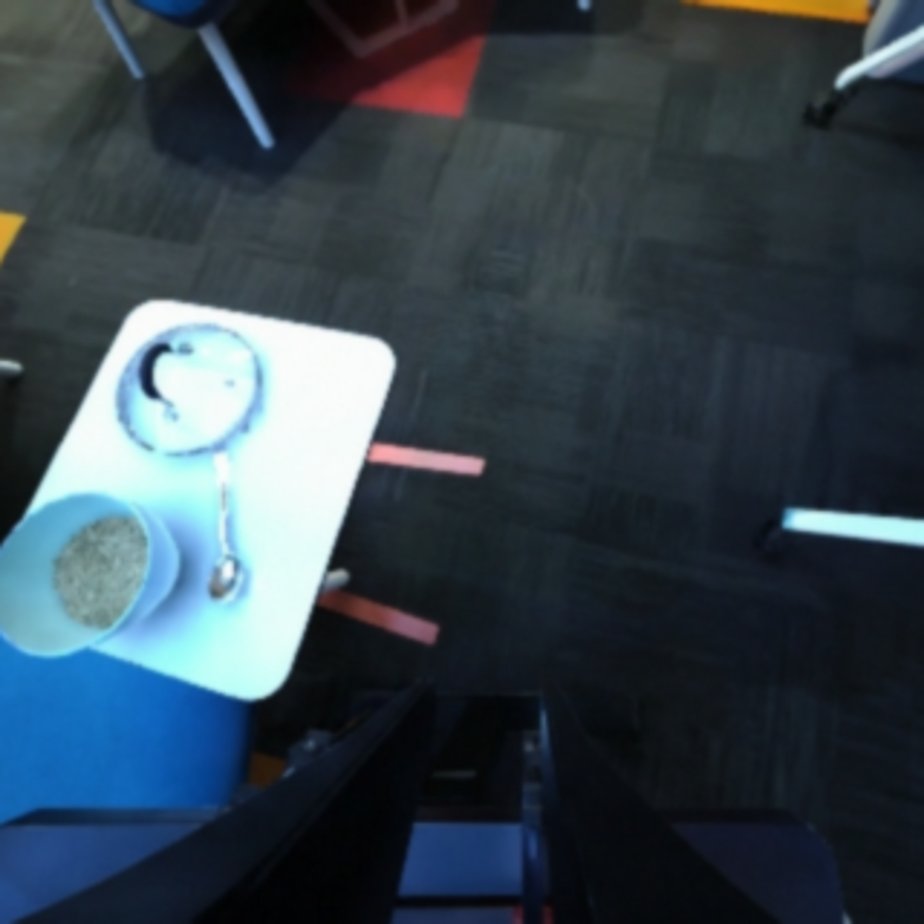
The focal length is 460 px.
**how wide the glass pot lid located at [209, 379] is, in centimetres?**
approximately 16.8 centimetres

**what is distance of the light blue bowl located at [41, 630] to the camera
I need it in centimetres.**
approximately 44.4 centimetres

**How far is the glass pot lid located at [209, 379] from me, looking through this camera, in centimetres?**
approximately 53.5 centimetres

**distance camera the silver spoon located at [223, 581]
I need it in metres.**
approximately 0.497 metres

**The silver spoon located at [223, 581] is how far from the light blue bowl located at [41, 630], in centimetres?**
approximately 15.2 centimetres

